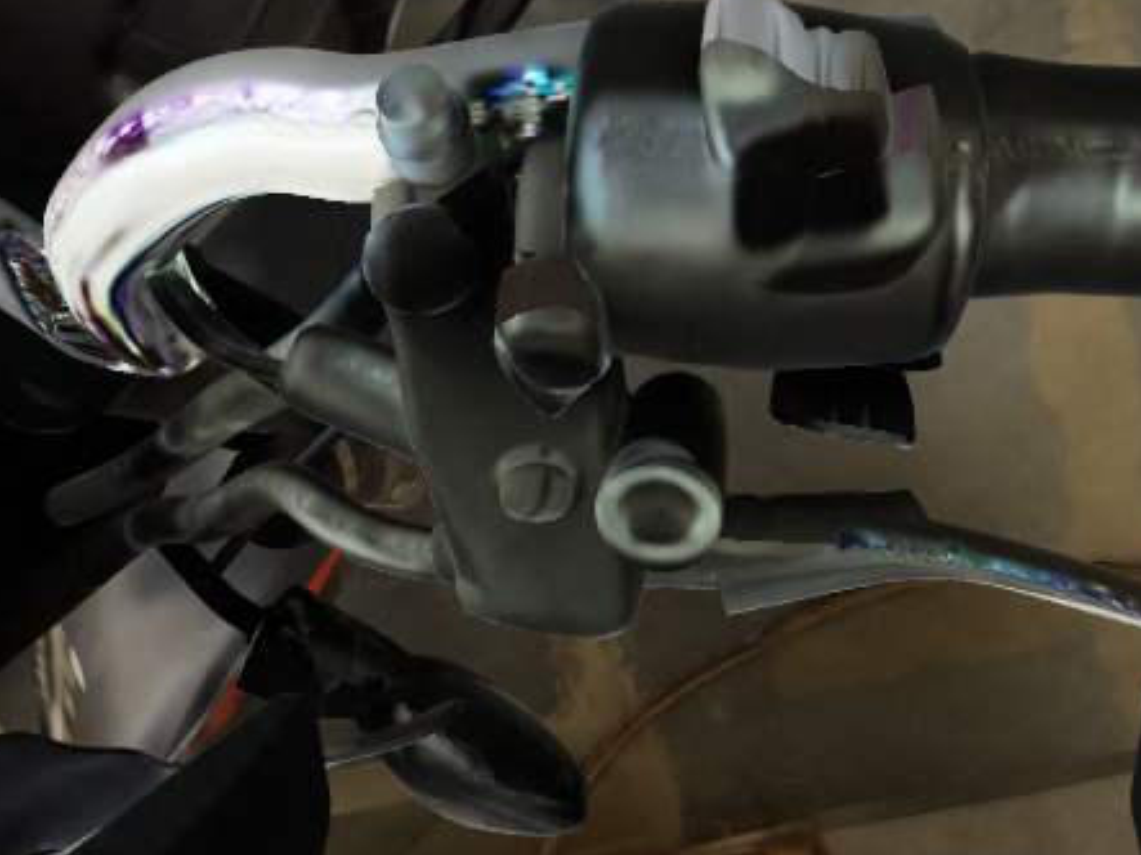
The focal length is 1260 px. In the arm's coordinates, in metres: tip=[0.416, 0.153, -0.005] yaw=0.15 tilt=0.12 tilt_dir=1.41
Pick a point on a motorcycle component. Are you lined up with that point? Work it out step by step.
Motorcycle component: at (830, 104)
Spot straight below the gripper: (697, 365)
Gap right in the image ≈ 0.016 m
Gap up in the image ≈ 0.042 m
Image right, in the arm's axes = (cos(yaw), sin(yaw)) = (cos(0.15), sin(0.15)) = (0.989, 0.149)
Image up, in the arm's axes = (-sin(yaw), cos(yaw)) = (-0.149, 0.989)
Move = gap right × image right + gap up × image up = 0.016 × (0.989, 0.149) + 0.042 × (-0.149, 0.989) = (0.010, 0.044) m
New position = tip + move = (0.416, 0.153) + (0.010, 0.044) = (0.426, 0.197) m
Distance to move = √(0.010² + 0.044²) = 0.045 m
Lined up (within 0.02 m)? 0.045 ≥ 0.02, so no
